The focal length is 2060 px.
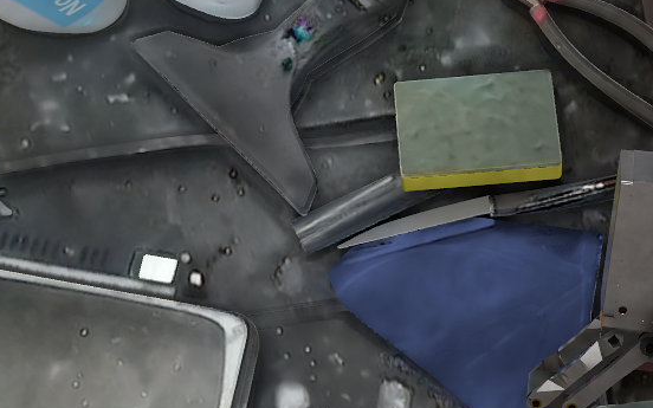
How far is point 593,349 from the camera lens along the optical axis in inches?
41.26

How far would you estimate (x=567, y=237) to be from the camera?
1.338 meters

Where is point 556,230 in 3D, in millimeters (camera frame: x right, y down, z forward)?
(149, 17, 1340)

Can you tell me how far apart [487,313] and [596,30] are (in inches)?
8.29

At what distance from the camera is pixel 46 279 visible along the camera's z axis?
52.86 inches

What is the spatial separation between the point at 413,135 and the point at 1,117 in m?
0.281

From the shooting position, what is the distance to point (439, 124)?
4.414 feet

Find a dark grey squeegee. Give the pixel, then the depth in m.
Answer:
(260, 105), 1.369 m

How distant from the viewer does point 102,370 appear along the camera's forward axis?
131.8 cm

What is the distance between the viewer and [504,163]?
1326 mm

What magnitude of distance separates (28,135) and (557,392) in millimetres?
481

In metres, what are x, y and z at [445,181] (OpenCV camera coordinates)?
(0.077, -0.015, 1.337)

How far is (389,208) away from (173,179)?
148 mm

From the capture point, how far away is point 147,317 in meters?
1.331

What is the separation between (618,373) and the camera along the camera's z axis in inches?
41.33

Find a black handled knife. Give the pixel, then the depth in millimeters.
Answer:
[594,189], 1340 millimeters
